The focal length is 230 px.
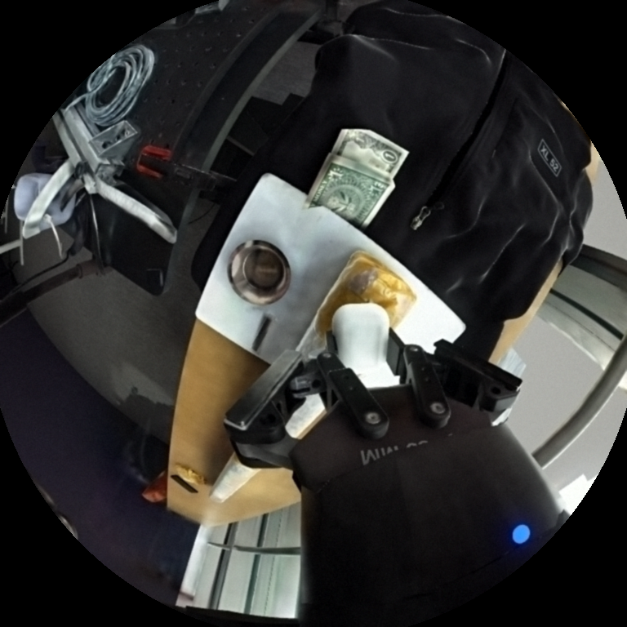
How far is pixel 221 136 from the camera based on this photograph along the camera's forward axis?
165mm

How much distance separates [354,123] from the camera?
0.154m

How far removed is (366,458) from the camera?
6.0 cm

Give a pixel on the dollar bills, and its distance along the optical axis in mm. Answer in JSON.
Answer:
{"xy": [356, 182], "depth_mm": 185}

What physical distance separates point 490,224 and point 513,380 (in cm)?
20.2

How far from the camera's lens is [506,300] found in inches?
8.19

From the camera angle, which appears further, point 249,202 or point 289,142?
point 249,202

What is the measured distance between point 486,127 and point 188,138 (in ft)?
1.085

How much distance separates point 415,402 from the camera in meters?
0.083

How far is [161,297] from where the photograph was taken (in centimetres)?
107.6

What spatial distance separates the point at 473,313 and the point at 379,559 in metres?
0.305

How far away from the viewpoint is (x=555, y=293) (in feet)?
1.185

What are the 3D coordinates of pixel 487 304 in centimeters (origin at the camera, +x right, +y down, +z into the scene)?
(22.3, -1.1, 22.8)

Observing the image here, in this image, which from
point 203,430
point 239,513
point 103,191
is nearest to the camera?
point 103,191

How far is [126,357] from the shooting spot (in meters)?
1.327

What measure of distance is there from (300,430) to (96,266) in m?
0.378

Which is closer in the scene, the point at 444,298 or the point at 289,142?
the point at 289,142

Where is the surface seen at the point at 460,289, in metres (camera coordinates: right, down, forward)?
(0.186, -0.031, 0.243)

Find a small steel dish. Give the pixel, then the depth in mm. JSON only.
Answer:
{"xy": [267, 275], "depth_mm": 236}
